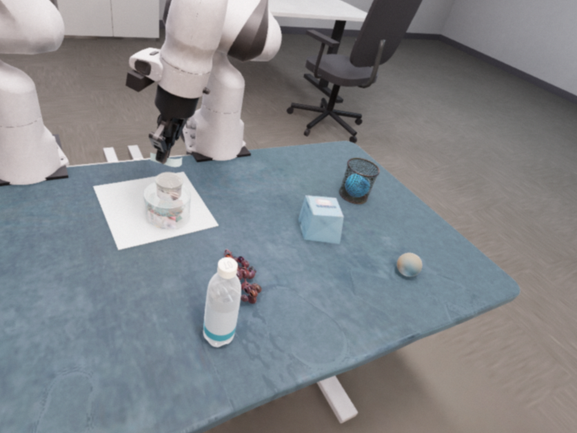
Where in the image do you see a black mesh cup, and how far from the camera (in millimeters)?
(347, 197), 1097 millimeters

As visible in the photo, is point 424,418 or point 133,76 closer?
point 133,76

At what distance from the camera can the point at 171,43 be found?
599mm

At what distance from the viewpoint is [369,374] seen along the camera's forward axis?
1.532 meters

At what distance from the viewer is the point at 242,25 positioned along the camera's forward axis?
2.165 ft

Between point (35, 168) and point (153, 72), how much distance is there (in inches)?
17.41

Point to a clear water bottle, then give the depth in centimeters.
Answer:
(216, 301), 59.3 centimeters

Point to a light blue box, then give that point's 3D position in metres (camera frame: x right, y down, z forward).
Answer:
[329, 225], at (0.092, 0.021, 0.903)

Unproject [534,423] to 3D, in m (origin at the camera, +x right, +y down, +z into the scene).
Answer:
(0.931, 0.787, 1.535)

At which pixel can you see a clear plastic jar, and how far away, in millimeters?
(160, 222), 832 millimeters

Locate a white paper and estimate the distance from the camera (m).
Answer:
(127, 201), 0.890 m

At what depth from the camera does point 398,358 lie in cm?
162.1

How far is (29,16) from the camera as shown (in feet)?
2.234

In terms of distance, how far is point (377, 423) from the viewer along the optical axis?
4.570ft

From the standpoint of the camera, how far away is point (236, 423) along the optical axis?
1.278 m

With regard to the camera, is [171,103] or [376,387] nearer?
[171,103]

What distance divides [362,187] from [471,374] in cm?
108.9

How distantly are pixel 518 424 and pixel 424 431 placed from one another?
1.301 feet

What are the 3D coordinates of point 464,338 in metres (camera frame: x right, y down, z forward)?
(0.783, 0.542, 1.782)

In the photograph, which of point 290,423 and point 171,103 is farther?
point 290,423

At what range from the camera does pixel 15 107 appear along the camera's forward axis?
764mm

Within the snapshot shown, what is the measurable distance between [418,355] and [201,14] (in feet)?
5.087
